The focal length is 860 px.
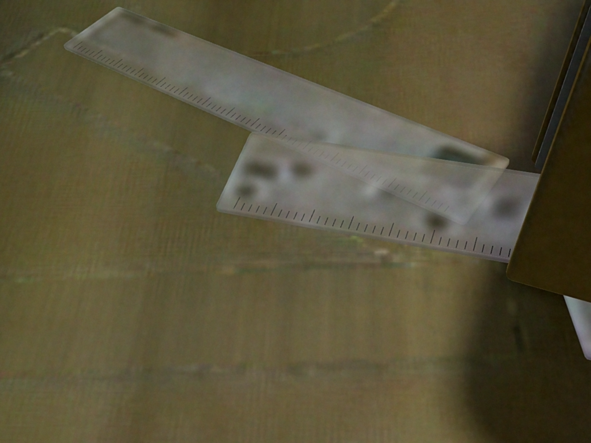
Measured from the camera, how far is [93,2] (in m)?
0.325

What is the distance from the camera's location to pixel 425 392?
0.654ft

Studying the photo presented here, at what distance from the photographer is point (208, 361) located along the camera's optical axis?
8.26 inches

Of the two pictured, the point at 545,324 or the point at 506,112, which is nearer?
the point at 545,324

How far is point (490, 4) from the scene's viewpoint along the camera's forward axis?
0.304 meters

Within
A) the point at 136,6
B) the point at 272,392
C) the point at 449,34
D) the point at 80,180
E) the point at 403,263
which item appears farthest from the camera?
the point at 136,6

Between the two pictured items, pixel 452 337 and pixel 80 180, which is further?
pixel 80 180

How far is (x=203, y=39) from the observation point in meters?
0.303

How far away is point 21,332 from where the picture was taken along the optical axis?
0.723 feet

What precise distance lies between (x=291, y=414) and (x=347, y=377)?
1.6 centimetres

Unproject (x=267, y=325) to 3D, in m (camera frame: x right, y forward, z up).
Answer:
(-0.007, 0.216, -0.026)

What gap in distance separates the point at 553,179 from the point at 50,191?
15.3 cm

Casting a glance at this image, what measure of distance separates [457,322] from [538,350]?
0.020 metres

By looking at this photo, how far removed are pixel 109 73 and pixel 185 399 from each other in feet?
0.444

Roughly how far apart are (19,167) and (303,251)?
0.096m

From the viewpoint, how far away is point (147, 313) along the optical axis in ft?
0.726

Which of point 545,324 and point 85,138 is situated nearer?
point 545,324

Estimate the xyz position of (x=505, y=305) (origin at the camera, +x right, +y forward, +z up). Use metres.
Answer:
(0.053, 0.214, -0.021)

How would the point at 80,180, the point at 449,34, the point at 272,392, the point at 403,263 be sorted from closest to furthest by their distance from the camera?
the point at 272,392 < the point at 403,263 < the point at 80,180 < the point at 449,34

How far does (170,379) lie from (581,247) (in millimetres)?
100

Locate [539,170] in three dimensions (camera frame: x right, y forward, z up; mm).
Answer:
(70, 246, 15)

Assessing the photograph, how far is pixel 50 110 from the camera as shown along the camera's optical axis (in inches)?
11.10

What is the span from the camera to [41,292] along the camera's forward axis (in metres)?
0.229
